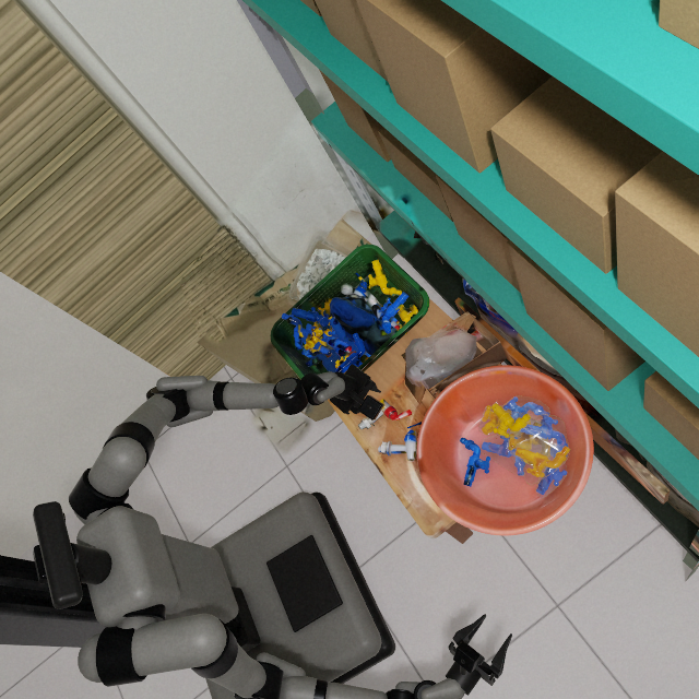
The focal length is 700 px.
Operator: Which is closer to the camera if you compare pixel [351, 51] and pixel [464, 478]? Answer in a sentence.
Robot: Looking at pixel [351, 51] and pixel [464, 478], the camera sits closer to pixel [351, 51].
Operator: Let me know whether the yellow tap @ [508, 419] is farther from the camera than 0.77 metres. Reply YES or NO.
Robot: YES.
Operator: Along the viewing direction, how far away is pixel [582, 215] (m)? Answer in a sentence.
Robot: From the lens, pixel [582, 215] is about 0.82 metres away.
